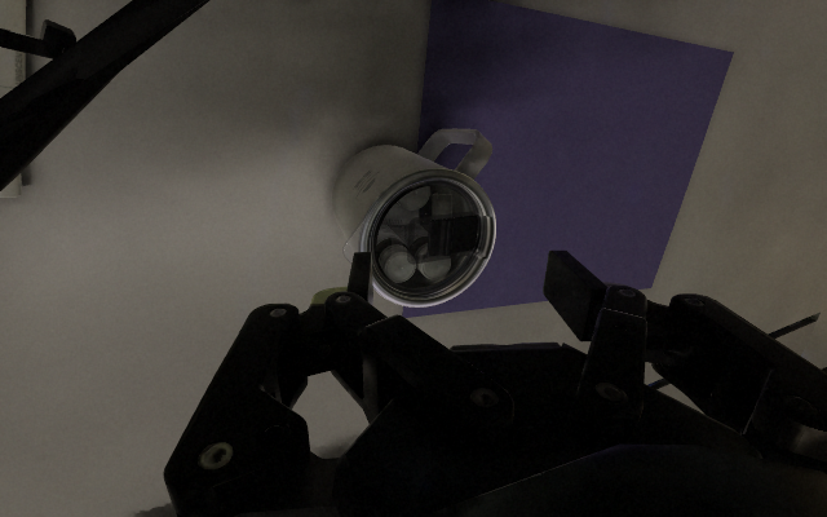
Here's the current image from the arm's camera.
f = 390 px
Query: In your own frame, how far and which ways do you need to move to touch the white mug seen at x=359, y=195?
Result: left 4.6 cm; up 1.4 cm; forward 6.9 cm
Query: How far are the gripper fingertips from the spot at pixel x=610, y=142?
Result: 28.4 cm
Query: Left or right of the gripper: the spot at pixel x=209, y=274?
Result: left
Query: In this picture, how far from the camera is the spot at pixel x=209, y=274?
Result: 28.9 cm
